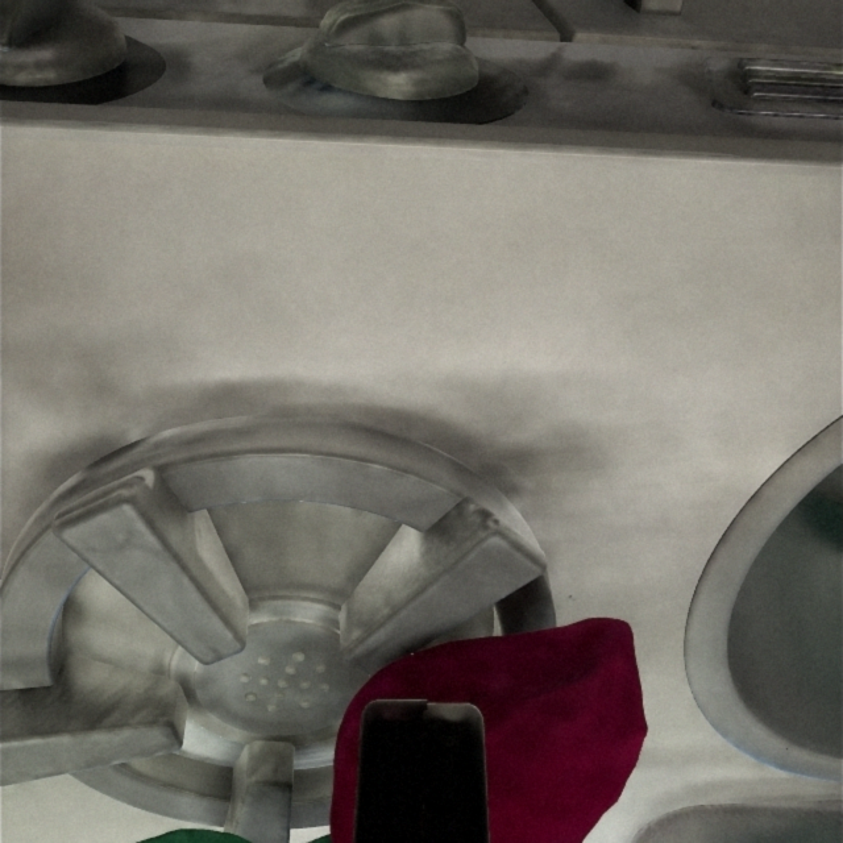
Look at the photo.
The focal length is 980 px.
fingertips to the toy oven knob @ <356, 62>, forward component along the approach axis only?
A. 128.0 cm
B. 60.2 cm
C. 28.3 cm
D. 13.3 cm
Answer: D. 13.3 cm
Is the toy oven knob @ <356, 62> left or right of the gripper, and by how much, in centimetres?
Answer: 1.3 cm to the left
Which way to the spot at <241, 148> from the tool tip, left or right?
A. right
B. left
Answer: B. left
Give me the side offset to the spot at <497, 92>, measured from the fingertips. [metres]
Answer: 0.016 m to the right
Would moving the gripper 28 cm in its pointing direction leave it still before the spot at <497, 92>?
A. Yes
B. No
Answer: B. No
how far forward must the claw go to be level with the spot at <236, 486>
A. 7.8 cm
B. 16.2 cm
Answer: A. 7.8 cm
